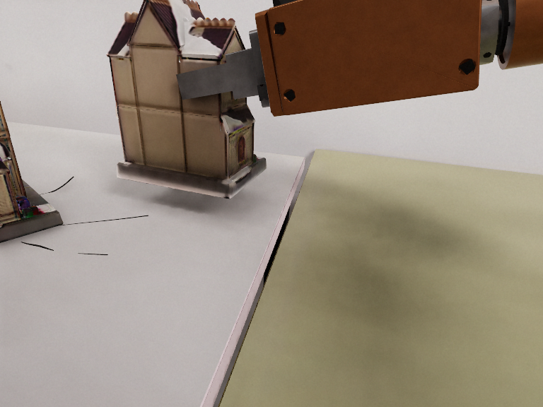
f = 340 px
What is the direct line distance between the spot at pixel x=51, y=108 and the spot at pixel x=429, y=363?
(A) 0.479 m
(B) 0.338 m
(C) 0.677 m
C

Work out how far the spot at pixel x=343, y=357 is from the camera's viewpoint.
(A) 0.166 m
(B) 0.118 m
(C) 0.233 m
(D) 0.084 m
A

I'm trying to tell which is farther from the camera, the spot at pixel x=51, y=108 or the spot at pixel x=253, y=295.
(A) the spot at pixel x=253, y=295
(B) the spot at pixel x=51, y=108
B

Which lies at the greater depth: the spot at pixel x=31, y=212 or the spot at pixel x=165, y=190?
(A) the spot at pixel x=165, y=190
(B) the spot at pixel x=31, y=212
A

